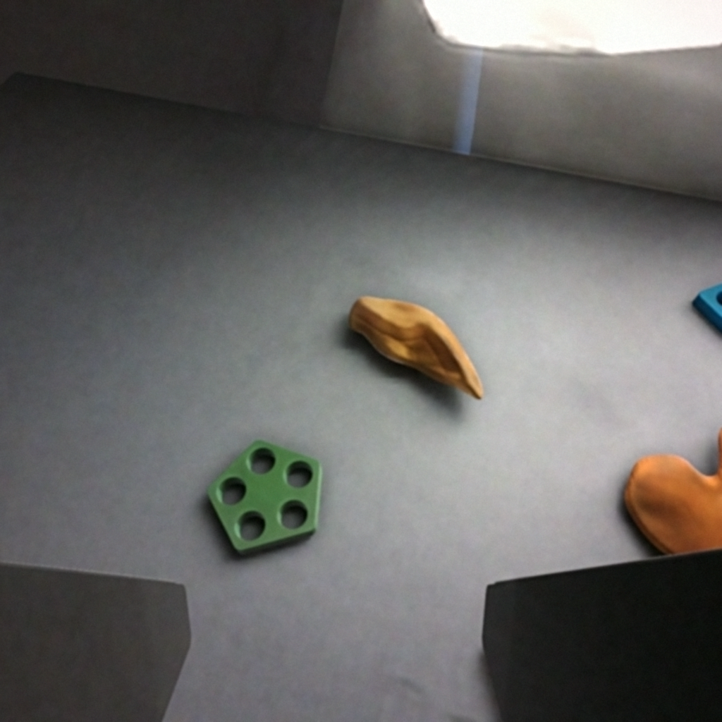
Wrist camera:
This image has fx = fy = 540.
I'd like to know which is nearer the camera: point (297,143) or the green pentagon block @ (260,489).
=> green pentagon block @ (260,489)
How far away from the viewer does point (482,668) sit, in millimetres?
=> 211
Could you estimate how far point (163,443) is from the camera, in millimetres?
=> 263
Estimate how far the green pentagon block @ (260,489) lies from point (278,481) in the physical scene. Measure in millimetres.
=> 9
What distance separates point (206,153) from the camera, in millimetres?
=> 375
